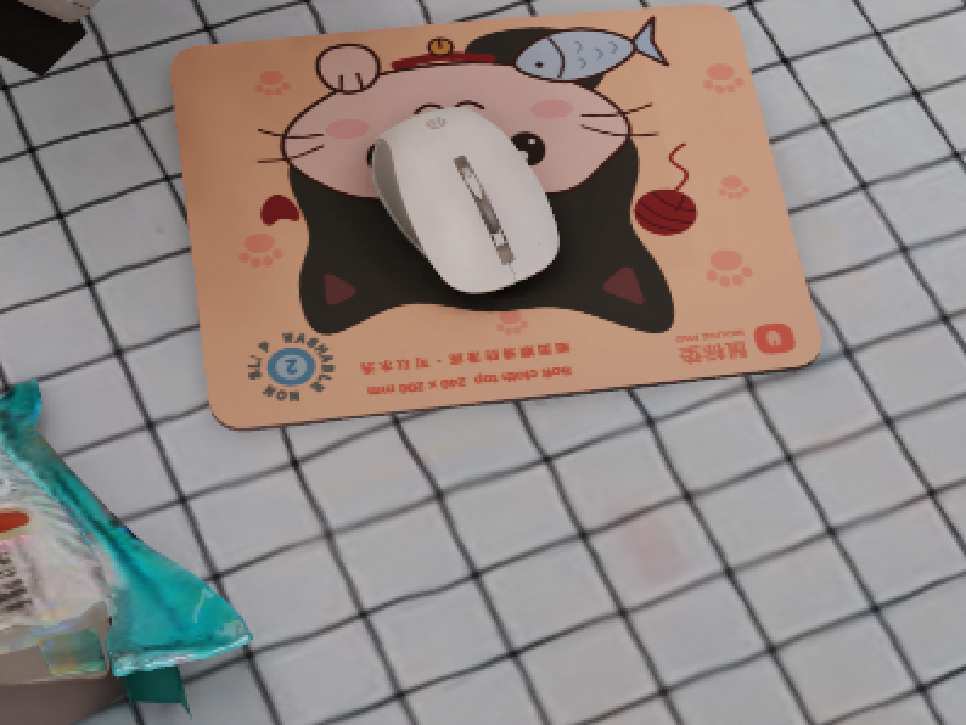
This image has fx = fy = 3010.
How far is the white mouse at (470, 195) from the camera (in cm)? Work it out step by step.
Real span ≈ 6.1 cm
Opposite edges: (407, 238), (525, 159)
Apparent span = √((525 - 407)² + (238 - 159)²) = 142 px
Depth = focal length · real span / apparent span = 3010 · 6.1 / 142 = 129.3 cm
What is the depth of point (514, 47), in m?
1.36
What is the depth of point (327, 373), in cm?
124.8
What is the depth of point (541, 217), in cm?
128.4
